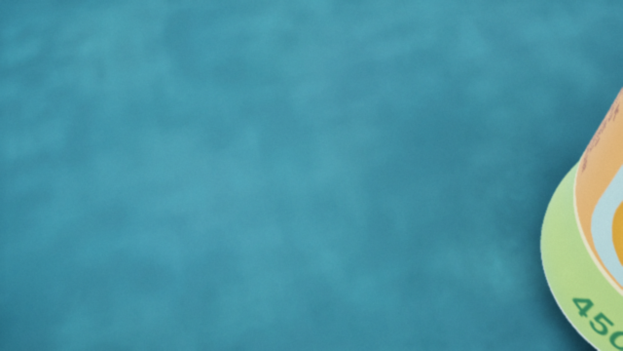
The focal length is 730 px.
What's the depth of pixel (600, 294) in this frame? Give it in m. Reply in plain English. The camera is separated from pixel (600, 294) by 0.163 metres.
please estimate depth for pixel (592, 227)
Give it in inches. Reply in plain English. Along the camera's viewing axis, pixel (592, 227) is 6.1 inches out.
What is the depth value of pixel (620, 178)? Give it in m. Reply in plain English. The range from the camera to pixel (620, 178) is 0.140 metres.
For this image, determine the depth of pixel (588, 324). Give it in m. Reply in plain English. From where the picture was taken, pixel (588, 324) is about 0.172 metres away.
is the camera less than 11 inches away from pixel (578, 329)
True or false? true
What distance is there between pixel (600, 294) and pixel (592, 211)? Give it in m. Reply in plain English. The 3D distance between pixel (600, 294) and pixel (592, 211) comes to 0.021 metres.
